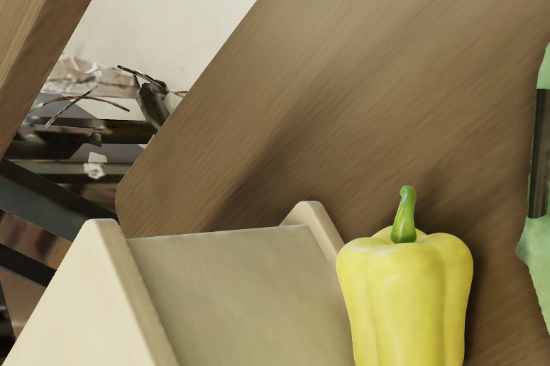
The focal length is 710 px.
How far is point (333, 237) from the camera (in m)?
0.318
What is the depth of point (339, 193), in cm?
32.3
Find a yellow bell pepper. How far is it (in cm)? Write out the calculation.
Pixel: (418, 330)
Opposite edges: (339, 284), (471, 284)
Span in pixels = 471 - 339 = 132 px
True span ≈ 4.8 cm
Depth = focal length * true span / span in pixels = 710 * 4.8 / 132 = 25.8 cm
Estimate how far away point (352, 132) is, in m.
0.318
